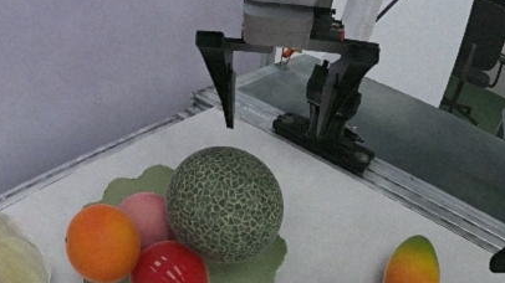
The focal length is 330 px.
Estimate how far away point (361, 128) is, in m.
0.680
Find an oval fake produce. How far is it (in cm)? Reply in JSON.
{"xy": [414, 253], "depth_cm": 33.4}
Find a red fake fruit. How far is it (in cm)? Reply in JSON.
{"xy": [162, 267], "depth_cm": 26.3}
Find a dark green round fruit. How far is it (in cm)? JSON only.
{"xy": [217, 200], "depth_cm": 27.5}
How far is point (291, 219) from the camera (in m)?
0.445
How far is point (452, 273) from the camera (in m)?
0.371
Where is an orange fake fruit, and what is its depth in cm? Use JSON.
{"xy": [110, 248], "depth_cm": 24.4}
